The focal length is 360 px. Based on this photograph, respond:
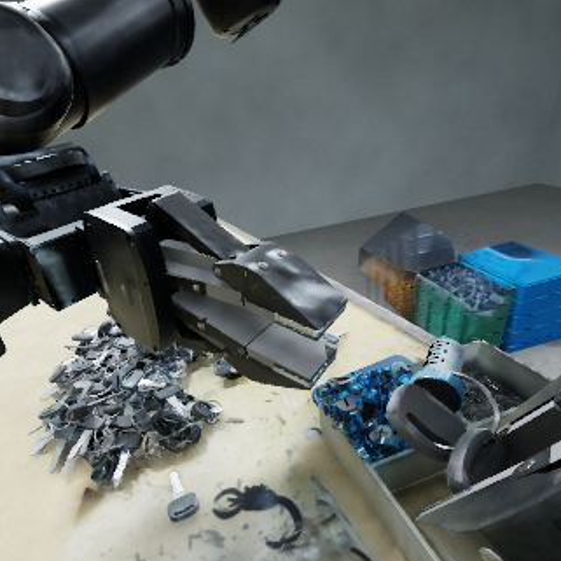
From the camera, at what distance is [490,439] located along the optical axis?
105mm

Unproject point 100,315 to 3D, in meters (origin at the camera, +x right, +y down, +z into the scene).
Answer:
(-0.336, 0.080, 0.639)

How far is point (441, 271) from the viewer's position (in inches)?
72.66

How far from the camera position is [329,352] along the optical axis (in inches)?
6.85

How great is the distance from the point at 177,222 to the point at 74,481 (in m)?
0.293

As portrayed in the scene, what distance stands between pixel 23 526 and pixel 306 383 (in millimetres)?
302

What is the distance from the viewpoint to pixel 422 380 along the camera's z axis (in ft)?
0.400

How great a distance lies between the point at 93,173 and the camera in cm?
26.9

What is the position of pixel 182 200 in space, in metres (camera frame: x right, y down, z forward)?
(-0.050, -0.034, 0.184)

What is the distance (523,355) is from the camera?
1.656 meters

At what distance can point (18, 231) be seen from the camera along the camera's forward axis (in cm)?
22.6

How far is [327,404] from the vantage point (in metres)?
0.286

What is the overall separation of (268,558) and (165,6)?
1.440 ft
